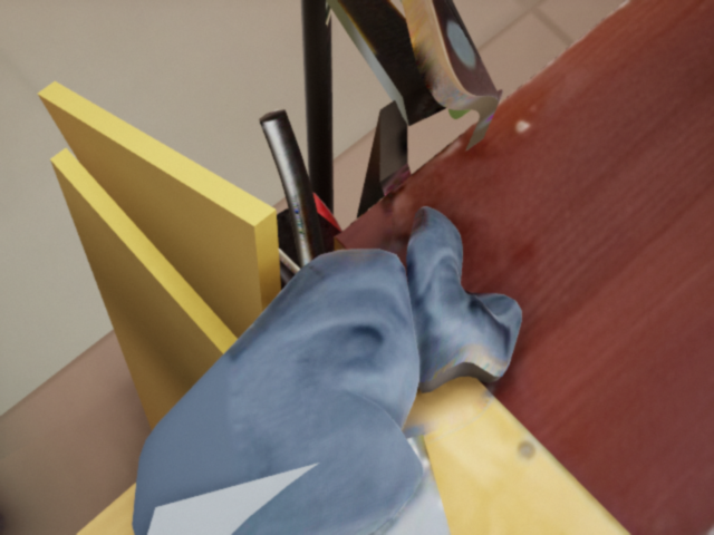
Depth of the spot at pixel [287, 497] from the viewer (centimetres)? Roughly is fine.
around 75 centimeters
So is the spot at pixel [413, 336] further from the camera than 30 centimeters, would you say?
yes
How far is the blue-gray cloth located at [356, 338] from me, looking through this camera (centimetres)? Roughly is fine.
around 81 centimeters
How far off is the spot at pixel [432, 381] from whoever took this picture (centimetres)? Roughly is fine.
around 83 centimeters
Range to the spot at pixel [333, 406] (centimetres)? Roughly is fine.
around 78 centimeters
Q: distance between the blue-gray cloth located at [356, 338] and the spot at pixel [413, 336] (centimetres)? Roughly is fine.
around 3 centimeters
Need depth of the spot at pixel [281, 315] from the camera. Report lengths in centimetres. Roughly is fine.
around 83 centimeters
